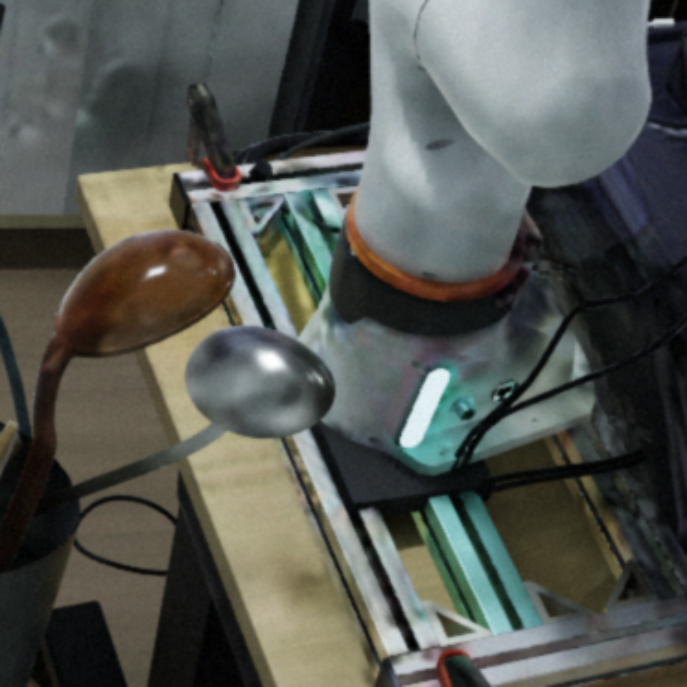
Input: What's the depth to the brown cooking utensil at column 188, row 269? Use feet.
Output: 3.1 feet
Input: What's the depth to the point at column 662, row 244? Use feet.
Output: 4.5 feet
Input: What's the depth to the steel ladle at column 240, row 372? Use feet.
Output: 2.9 feet
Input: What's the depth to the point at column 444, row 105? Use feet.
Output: 4.2 feet
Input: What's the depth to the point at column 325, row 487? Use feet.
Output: 4.5 feet
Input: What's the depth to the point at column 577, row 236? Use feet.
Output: 4.8 feet
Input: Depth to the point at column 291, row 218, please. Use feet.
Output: 5.2 feet
